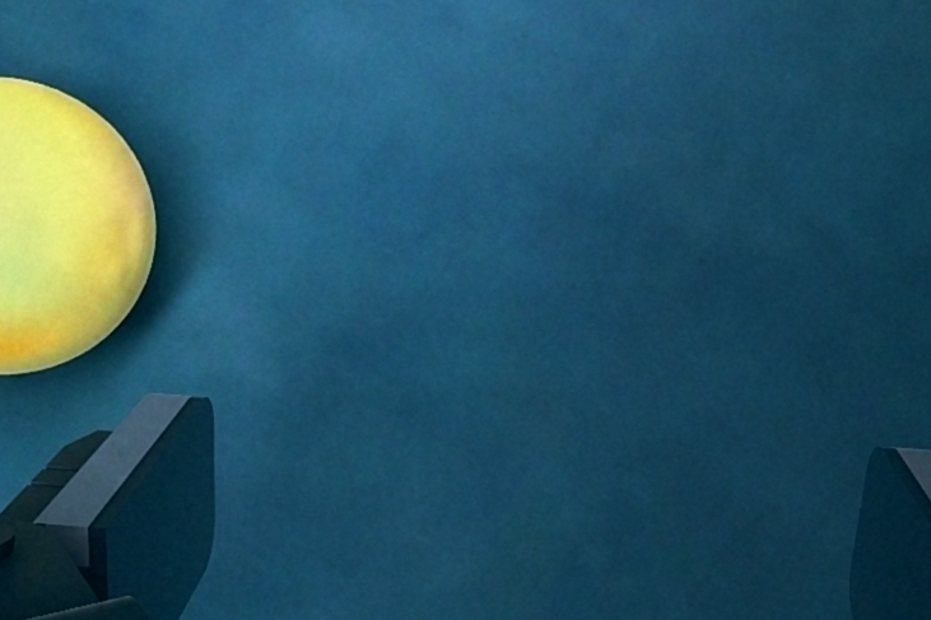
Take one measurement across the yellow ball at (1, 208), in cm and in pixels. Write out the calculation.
Actual size ≈ 4.9 cm
Edge pixels: (1, 77), (1, 374)
Apparent size = 374 − 77 = 297 px
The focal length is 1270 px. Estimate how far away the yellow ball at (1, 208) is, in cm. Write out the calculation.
Distance = focal length × actual size / apparent size = 1270 × 4.9 / 297 = 21.0 cm
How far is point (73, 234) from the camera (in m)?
0.203
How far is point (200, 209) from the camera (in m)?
0.246
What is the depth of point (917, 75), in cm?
25.1
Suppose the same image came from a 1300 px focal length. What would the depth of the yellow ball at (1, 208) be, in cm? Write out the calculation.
Distance = focal length × actual size / apparent size = 1300 × 4.9 / 297 = 21.4 cm
